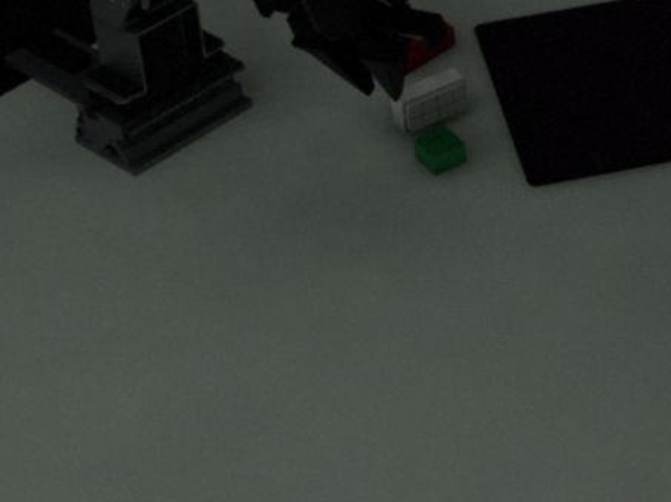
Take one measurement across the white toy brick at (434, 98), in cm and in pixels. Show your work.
Actual size ≈ 6.8 cm
Edge pixels: (392, 116), (466, 85)
Size in pixels = sqrt((466 - 392)^2 + (116 - 85)^2) = 80 px
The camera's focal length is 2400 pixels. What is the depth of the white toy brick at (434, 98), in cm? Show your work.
Distance = focal length * actual size / size in pixels = 2400 * 6.8 / 80 = 204.0 cm
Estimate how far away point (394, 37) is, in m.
1.84
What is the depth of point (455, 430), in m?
1.76
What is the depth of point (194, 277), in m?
1.91
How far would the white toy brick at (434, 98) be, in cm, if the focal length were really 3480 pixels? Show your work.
Distance = focal length * actual size / size in pixels = 3480 * 6.8 / 80 = 295.8 cm
